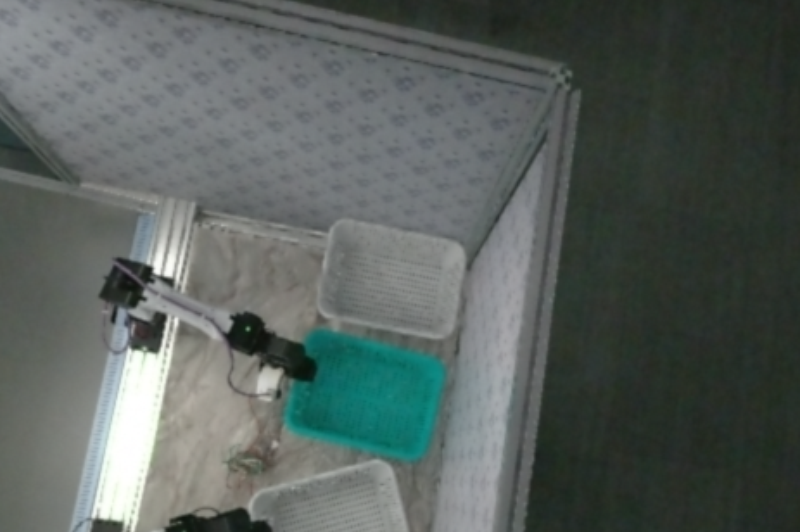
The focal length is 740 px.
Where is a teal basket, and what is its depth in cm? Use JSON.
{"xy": [361, 439], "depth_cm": 188.0}
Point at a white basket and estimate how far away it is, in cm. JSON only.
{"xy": [261, 501], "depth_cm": 179.6}
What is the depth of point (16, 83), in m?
1.413
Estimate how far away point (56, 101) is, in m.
1.462
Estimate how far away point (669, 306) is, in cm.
296.1
